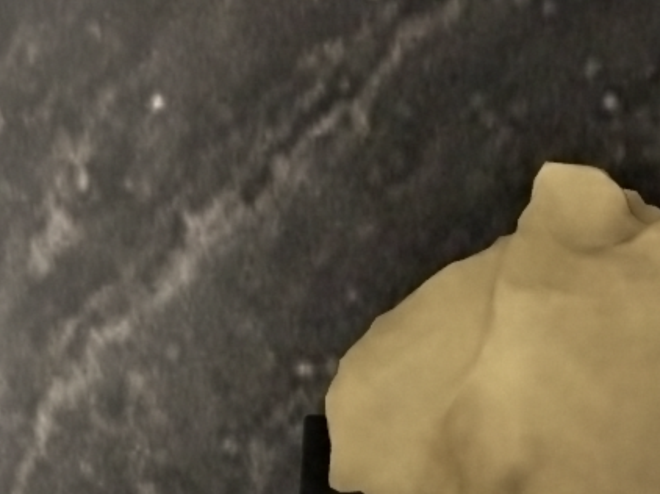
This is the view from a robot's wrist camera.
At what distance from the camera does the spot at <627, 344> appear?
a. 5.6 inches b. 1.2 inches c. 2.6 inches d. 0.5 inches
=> a
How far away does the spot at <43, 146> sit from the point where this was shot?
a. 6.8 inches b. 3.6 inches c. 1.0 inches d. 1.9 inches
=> a
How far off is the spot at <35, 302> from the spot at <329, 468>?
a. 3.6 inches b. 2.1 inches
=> b
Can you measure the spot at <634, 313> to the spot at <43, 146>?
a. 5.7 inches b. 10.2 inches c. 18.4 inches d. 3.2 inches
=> d
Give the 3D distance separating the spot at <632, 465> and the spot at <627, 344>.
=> 0.5 inches
